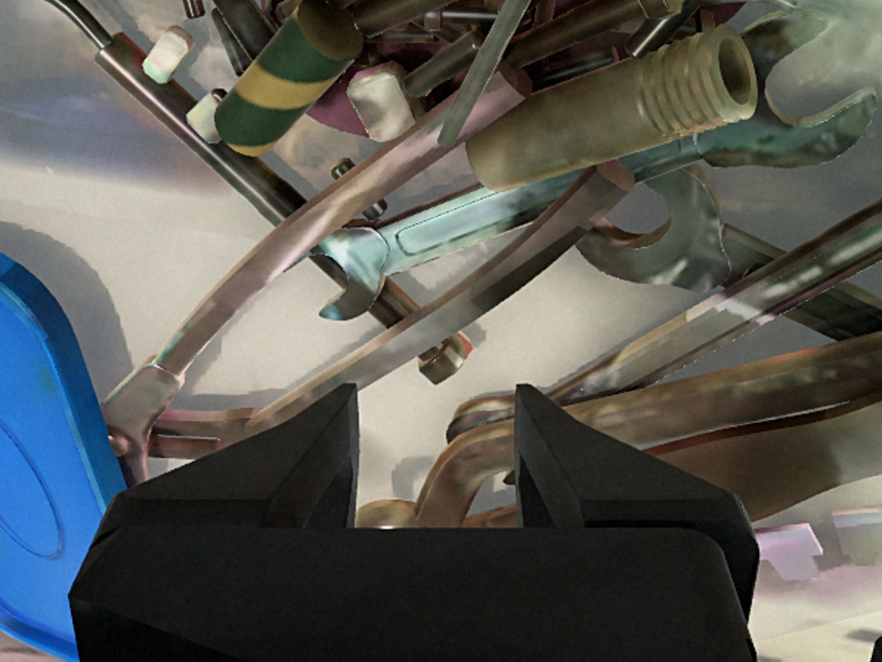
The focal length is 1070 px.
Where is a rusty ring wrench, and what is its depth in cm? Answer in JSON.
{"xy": [711, 393], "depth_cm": 24.8}
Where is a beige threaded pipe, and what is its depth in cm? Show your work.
Location: (613, 121)
Edges: (468, 159), (753, 64)
Size in pixels = √((753 - 468)² + (159 - 64)²) = 300 px
Real size ≈ 5.6 cm
Distance = focal length · real size / size in pixels = 1070 · 5.6 / 300 = 20.0 cm
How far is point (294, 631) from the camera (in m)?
0.11
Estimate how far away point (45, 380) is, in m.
0.31
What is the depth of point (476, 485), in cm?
29.4
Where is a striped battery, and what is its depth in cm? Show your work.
Location: (243, 115)
Edges: (260, 54), (316, 100)
Size in pixels = √((316 - 260)² + (100 - 54)²) = 72 px
Real size ≈ 1.4 cm
Distance = focal length · real size / size in pixels = 1070 · 1.4 / 72 = 20.8 cm
